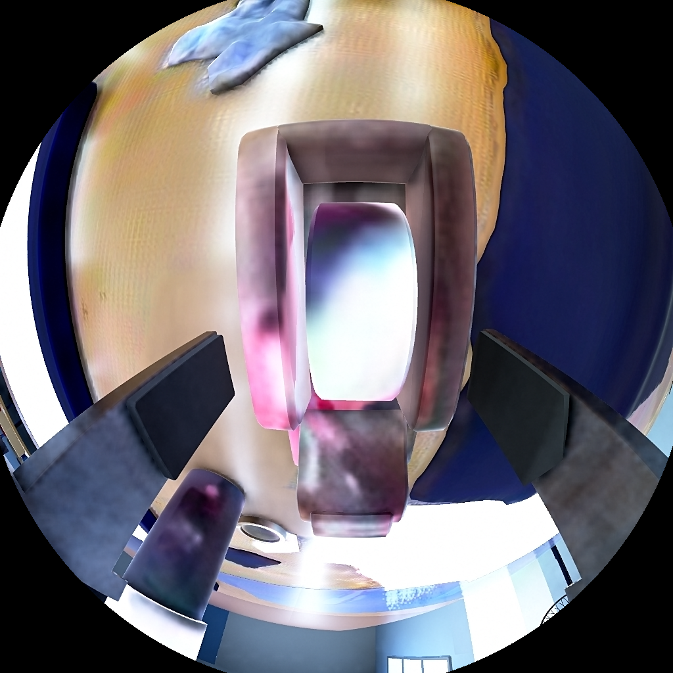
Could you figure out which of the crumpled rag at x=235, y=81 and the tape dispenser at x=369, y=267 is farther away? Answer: the crumpled rag
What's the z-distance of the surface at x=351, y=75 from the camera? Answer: 70 millimeters
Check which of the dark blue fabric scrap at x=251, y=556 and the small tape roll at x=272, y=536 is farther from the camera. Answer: the dark blue fabric scrap
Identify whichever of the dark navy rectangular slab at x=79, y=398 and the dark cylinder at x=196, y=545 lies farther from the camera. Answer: the dark navy rectangular slab
